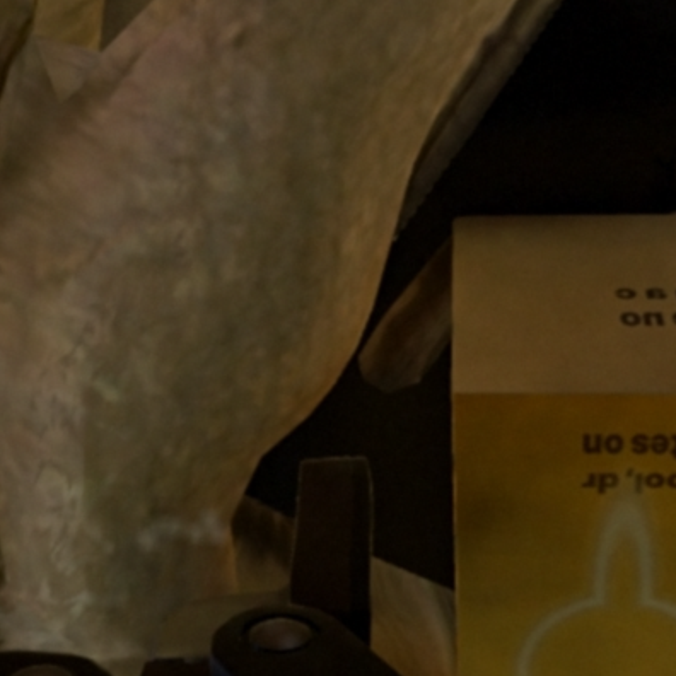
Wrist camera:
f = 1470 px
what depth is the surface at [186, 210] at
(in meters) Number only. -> 0.143
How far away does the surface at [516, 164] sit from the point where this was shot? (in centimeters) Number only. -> 18.1
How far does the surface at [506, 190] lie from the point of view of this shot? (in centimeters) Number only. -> 18.2
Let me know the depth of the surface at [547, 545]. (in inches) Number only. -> 6.3
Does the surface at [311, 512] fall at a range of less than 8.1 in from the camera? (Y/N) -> Y
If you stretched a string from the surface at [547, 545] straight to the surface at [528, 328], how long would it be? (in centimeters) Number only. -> 2.3
